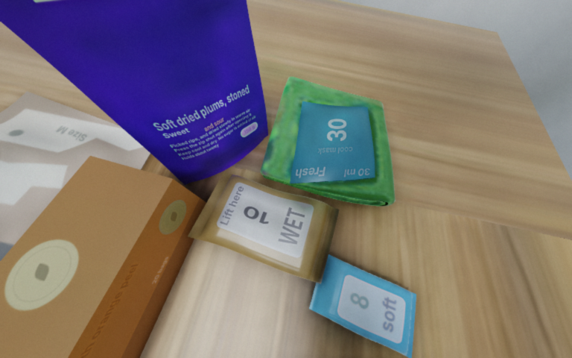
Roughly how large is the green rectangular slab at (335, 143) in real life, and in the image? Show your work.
True size ≈ 14.3 cm
Endpoints: (273, 126), (391, 159)
Apparent size = √((391 - 273)² + (159 - 126)²) = 123 px
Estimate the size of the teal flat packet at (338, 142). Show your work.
True size ≈ 8.8 cm
Endpoints: (296, 142), (372, 142)
Apparent size = 372 - 296 = 76 px
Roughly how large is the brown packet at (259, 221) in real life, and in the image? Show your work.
True size ≈ 13.0 cm
Endpoints: (205, 204), (330, 245)
Apparent size = √((330 - 205)² + (245 - 204)²) = 132 px
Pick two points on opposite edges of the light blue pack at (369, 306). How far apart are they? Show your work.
True size ≈ 4.9 cm
Endpoints: (357, 333), (382, 279)
Apparent size = √((382 - 357)² + (333 - 279)²) = 60 px
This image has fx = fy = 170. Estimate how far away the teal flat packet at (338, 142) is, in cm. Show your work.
Distance from the camera = focal length × true size / apparent size = 170 × 8.8 / 76 = 19.7 cm
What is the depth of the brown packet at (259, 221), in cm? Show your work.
Distance from the camera = focal length × true size / apparent size = 170 × 13.0 / 132 = 16.7 cm
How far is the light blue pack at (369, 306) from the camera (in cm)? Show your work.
Distance from the camera = focal length × true size / apparent size = 170 × 4.9 / 60 = 13.9 cm
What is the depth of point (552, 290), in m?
0.18
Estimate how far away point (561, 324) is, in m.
0.17
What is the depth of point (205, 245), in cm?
17.3
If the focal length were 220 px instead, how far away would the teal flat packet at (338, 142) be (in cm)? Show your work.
Distance from the camera = focal length × true size / apparent size = 220 × 8.8 / 76 = 25.5 cm
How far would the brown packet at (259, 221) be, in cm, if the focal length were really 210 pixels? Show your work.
Distance from the camera = focal length × true size / apparent size = 210 × 13.0 / 132 = 20.7 cm
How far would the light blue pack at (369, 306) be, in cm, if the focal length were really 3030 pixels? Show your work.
Distance from the camera = focal length × true size / apparent size = 3030 × 4.9 / 60 = 247.5 cm
